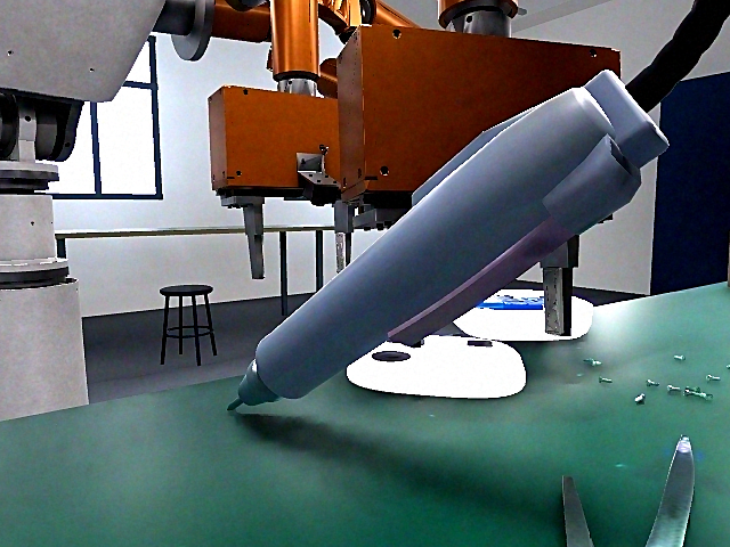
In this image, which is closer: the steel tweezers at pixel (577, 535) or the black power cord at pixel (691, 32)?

black power cord

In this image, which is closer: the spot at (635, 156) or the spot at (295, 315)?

spot at (635, 156)

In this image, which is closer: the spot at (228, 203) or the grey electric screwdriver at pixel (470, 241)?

grey electric screwdriver at pixel (470, 241)

